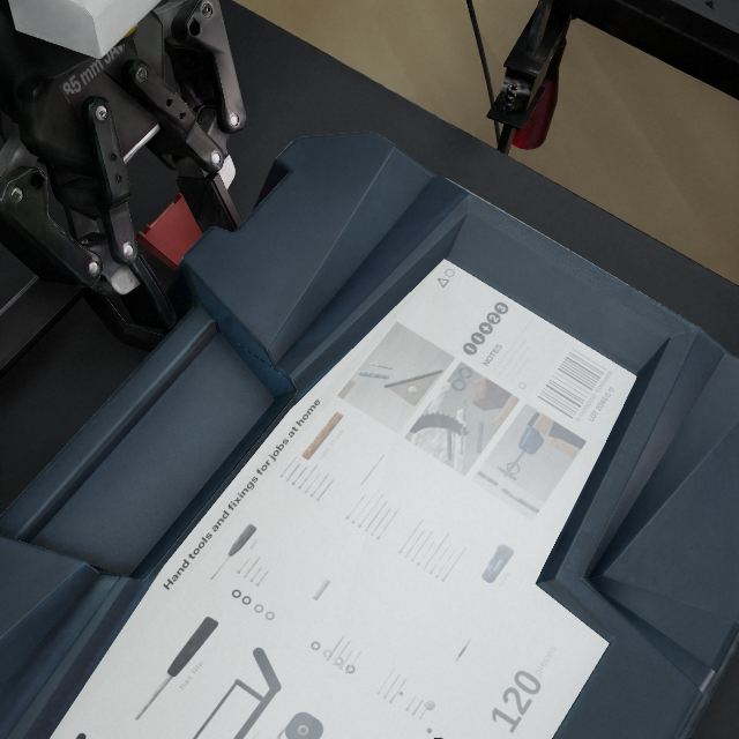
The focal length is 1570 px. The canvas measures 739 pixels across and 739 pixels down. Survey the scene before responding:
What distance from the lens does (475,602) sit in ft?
1.914

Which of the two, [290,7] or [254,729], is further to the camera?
[290,7]

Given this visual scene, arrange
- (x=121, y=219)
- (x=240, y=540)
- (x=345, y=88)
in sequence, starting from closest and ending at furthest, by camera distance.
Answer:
(x=240, y=540), (x=121, y=219), (x=345, y=88)

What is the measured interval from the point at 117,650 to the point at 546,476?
7.10 inches

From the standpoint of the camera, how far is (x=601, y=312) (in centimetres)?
66.1

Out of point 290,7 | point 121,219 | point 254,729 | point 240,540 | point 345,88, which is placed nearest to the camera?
point 254,729

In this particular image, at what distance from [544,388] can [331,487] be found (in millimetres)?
101

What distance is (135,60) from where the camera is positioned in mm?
610

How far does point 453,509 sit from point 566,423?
0.064 m

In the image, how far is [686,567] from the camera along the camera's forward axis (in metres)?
0.604

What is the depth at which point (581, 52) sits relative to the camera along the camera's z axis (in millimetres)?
1911

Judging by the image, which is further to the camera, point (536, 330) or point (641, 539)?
point (536, 330)

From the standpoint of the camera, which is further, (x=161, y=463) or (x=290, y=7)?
(x=290, y=7)

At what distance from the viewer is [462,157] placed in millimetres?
816

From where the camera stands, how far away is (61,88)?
23.23 inches

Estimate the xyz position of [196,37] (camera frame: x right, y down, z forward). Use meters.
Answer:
(-0.070, -0.135, 0.638)

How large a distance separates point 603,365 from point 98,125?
0.226 metres

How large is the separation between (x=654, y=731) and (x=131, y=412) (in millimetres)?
231

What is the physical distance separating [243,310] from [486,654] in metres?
0.170

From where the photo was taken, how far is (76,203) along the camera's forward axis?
2.042 ft

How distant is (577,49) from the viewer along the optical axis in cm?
191.3

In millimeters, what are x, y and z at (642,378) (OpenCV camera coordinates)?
(113, 4, 648)

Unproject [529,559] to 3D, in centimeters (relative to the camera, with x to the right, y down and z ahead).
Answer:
(6.1, 7.2, 59.6)
